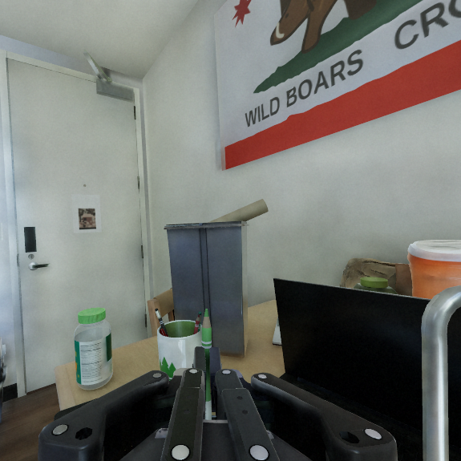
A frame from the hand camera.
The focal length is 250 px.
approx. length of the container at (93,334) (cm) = 13.8
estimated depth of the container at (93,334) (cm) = 53.9
